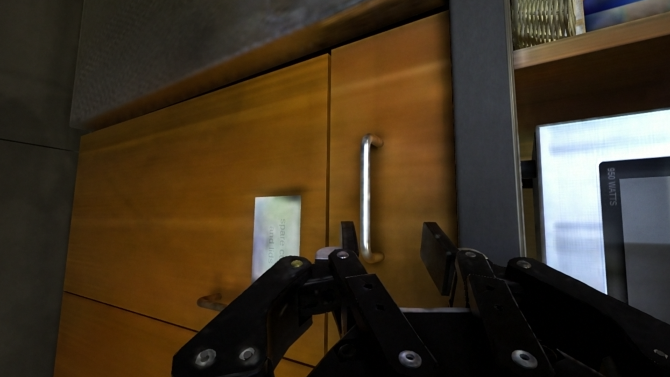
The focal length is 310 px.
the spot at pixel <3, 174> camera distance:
60 cm
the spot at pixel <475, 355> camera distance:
8 cm
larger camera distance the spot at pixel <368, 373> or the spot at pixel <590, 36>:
The spot at pixel <590, 36>
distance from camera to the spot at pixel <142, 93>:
44 cm
